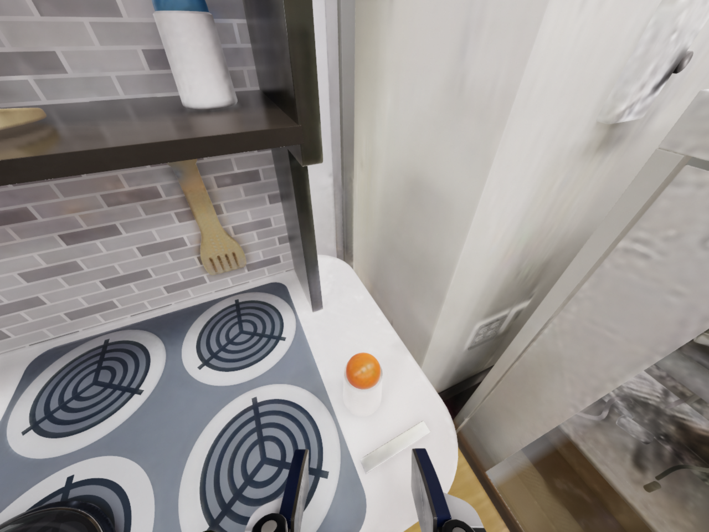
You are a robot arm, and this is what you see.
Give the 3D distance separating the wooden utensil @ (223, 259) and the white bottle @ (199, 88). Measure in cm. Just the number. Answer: 18.3
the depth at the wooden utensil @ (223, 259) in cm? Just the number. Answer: 30.4
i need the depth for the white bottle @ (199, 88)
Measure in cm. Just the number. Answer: 16.1
